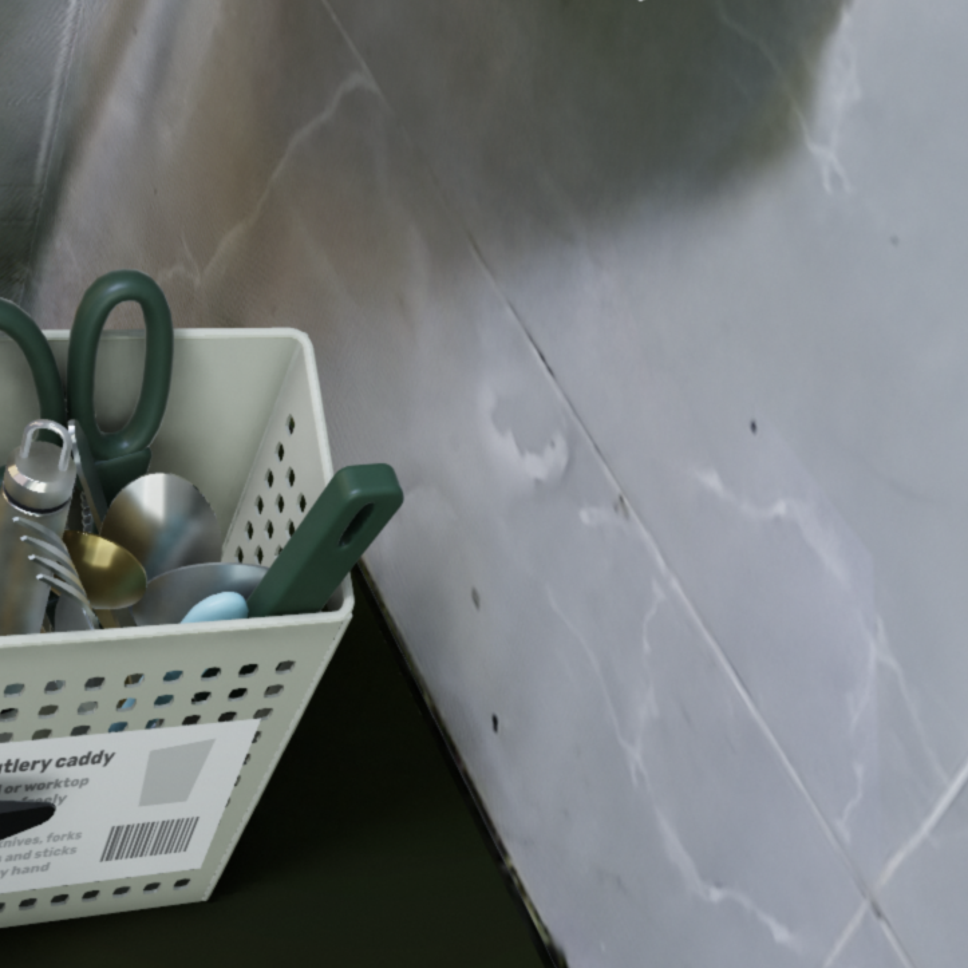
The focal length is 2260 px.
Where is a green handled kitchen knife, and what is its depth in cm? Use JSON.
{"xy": [312, 553], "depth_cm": 57.3}
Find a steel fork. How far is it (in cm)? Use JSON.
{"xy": [76, 617], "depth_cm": 59.0}
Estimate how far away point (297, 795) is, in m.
0.724
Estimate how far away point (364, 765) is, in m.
0.741
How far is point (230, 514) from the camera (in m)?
0.658
